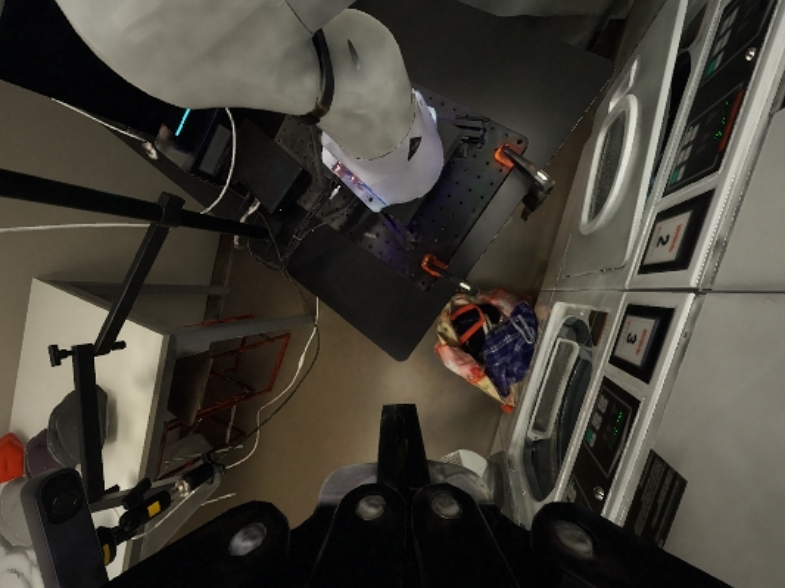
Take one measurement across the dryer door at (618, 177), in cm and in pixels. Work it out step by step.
Real size ≈ 58.1 cm
Opposite edges: (600, 269), (650, 26)
Size in pixels = √((650 - 600)² + (269 - 26)²) = 248 px
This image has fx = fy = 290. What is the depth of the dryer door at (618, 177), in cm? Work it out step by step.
Depth = focal length × real size / size in pixels = 290 × 58.1 / 248 = 67.9 cm
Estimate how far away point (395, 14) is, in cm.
54.2
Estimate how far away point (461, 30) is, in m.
0.506
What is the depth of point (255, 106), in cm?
23.1
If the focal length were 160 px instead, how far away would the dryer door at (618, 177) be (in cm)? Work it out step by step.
Depth = focal length × real size / size in pixels = 160 × 58.1 / 248 = 37.5 cm
